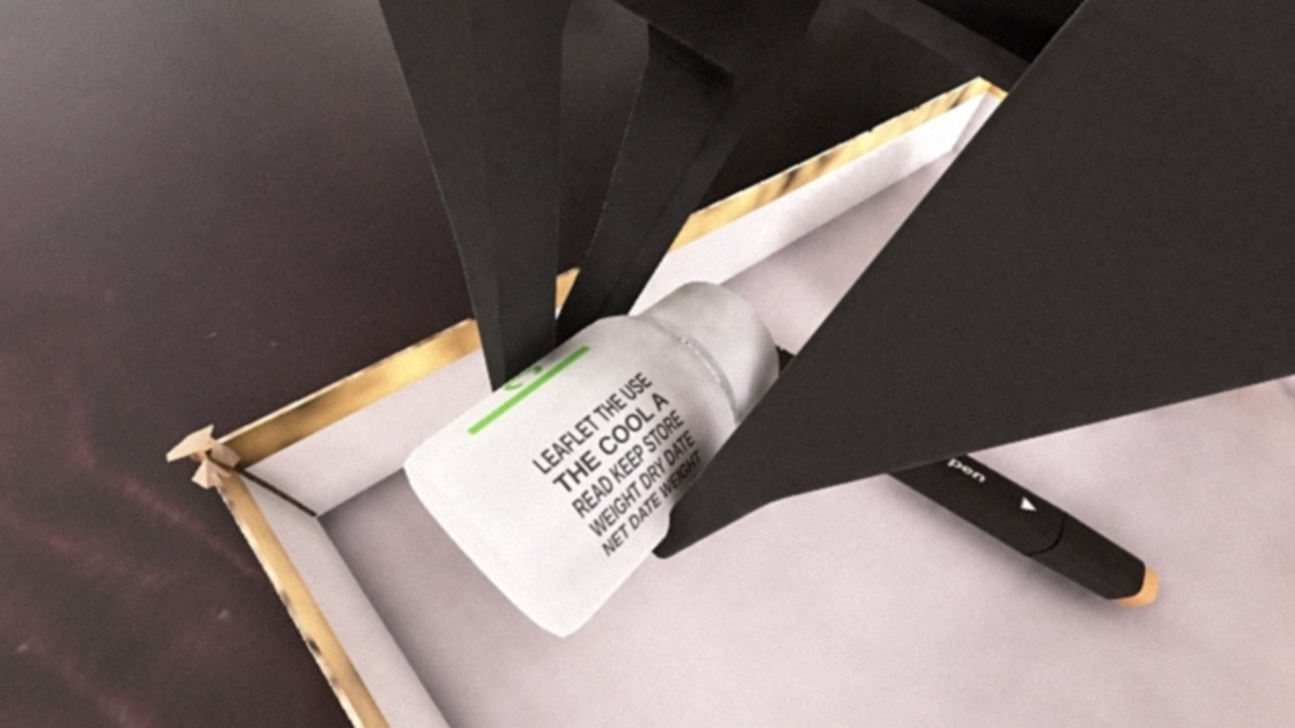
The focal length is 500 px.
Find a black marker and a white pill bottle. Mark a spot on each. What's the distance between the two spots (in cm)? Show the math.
Black marker: pixel (1097, 559), depth ≈ 13.6 cm
White pill bottle: pixel (556, 531), depth ≈ 5.7 cm
Gap in the image plane ≈ 13.3 cm
Depth gap = 13.6 - 5.7 = 7.9 cm
Straight-line distance = sqrt(gap in the image plane^2 + depth gap^2) = sqrt(13.3^2 + 7.9^2) = 15.5 cm
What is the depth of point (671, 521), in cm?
7.0
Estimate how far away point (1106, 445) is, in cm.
17.7
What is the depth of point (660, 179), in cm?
7.7
